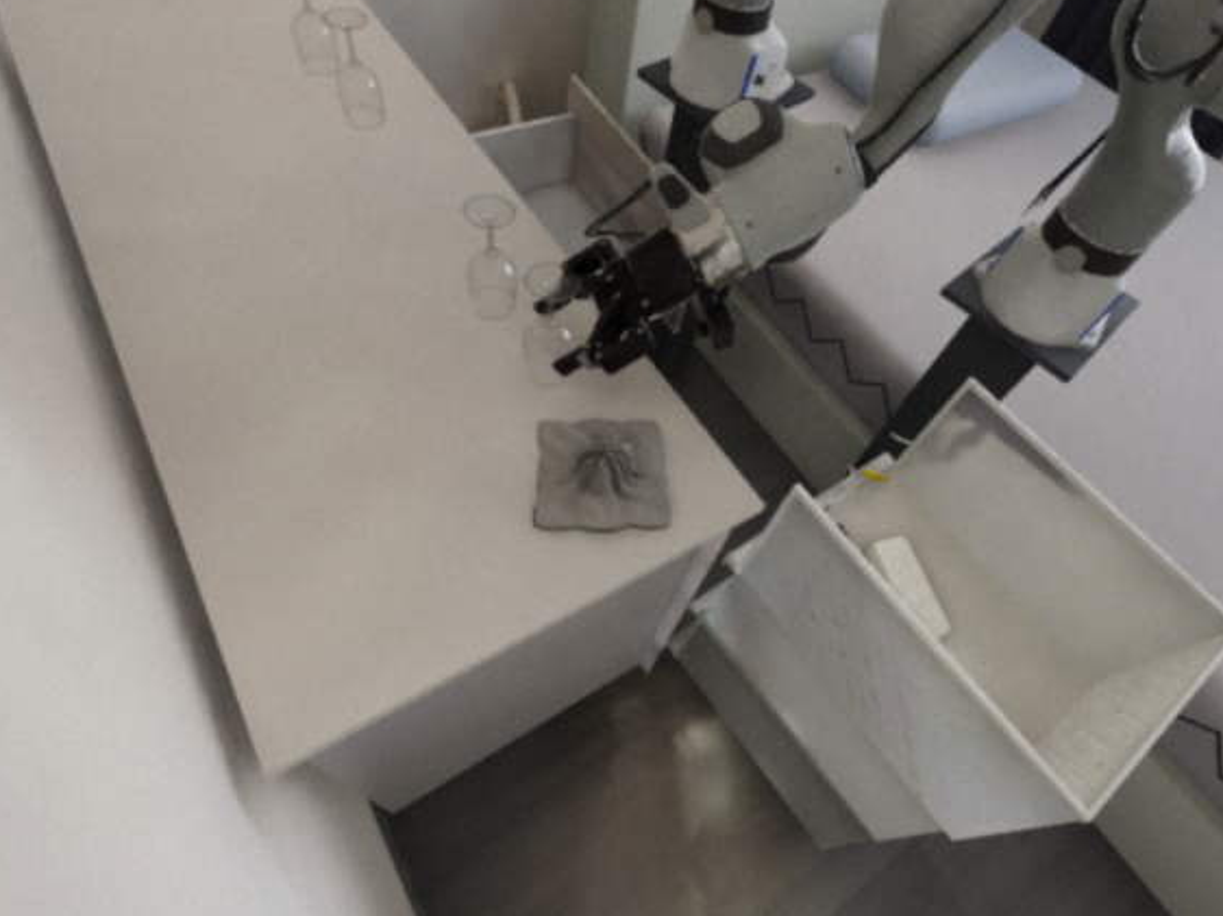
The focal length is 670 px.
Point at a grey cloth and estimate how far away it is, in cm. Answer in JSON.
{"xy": [597, 466], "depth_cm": 64.8}
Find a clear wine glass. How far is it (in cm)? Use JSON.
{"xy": [553, 288], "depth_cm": 65.0}
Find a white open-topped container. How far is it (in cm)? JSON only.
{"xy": [1006, 740], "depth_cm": 64.1}
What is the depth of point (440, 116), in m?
0.966
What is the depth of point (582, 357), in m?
0.669
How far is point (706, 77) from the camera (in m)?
1.032
